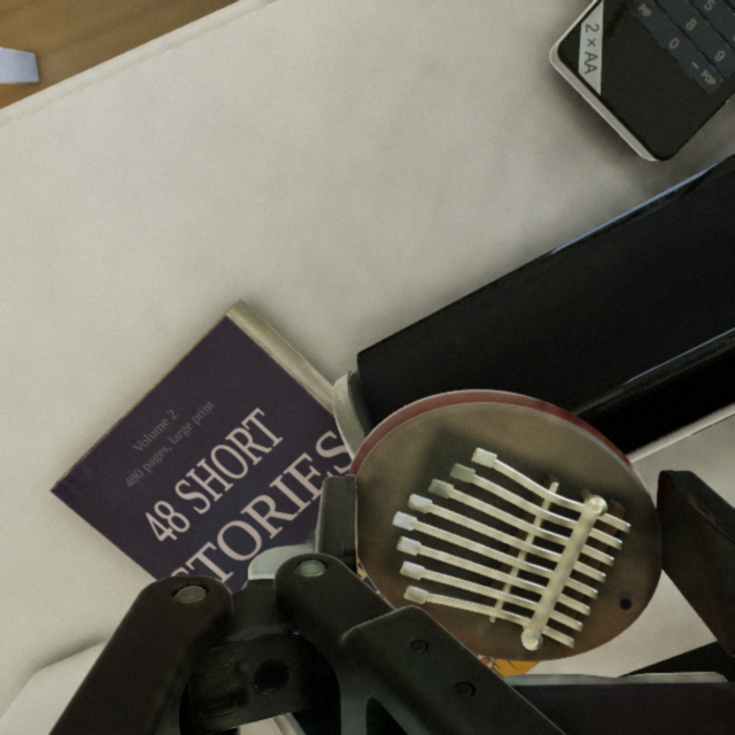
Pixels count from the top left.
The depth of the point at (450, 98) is 10 in.
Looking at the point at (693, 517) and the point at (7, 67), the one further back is the point at (7, 67).
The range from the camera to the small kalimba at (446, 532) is 6 in.
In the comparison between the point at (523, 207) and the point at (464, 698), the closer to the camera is the point at (464, 698).
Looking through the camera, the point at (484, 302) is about 10 in away.
